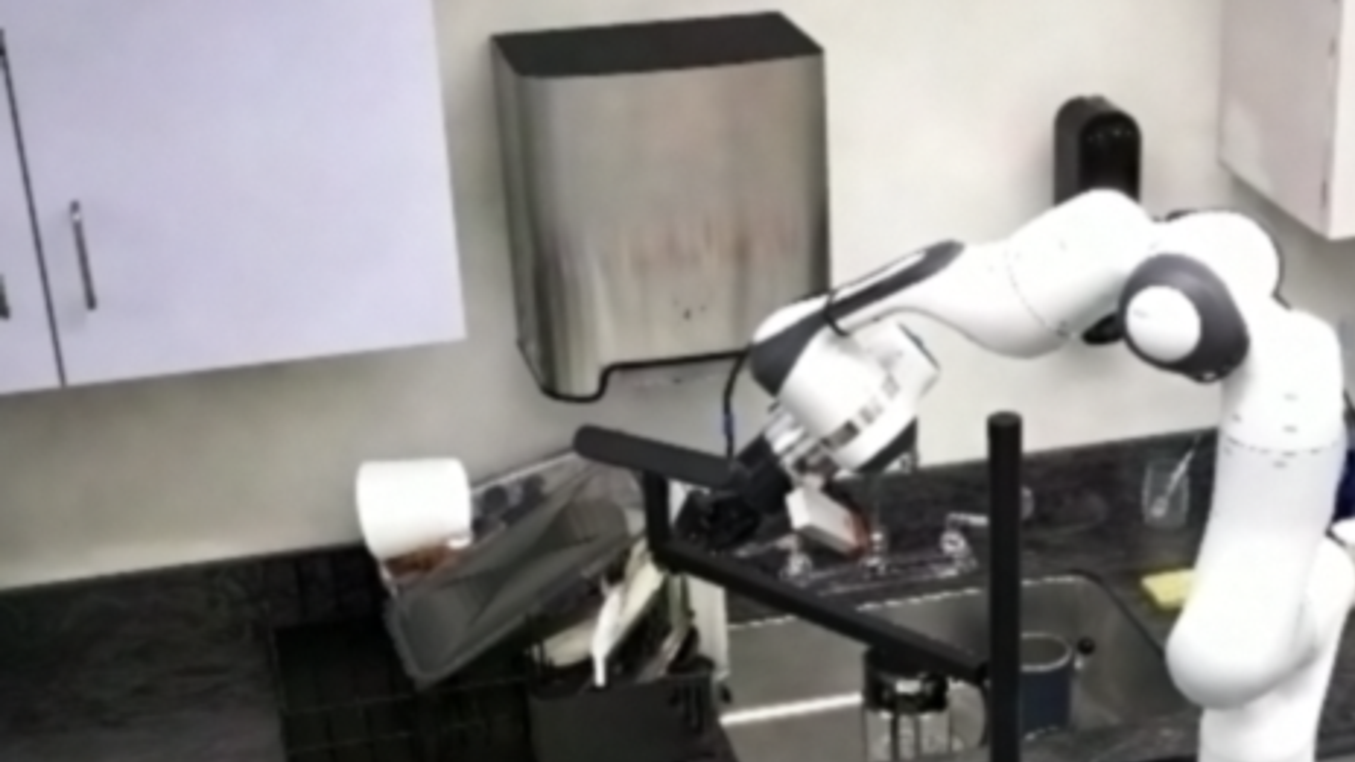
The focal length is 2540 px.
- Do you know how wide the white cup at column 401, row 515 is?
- 0.12m.
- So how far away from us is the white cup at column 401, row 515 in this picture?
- 2.83m.
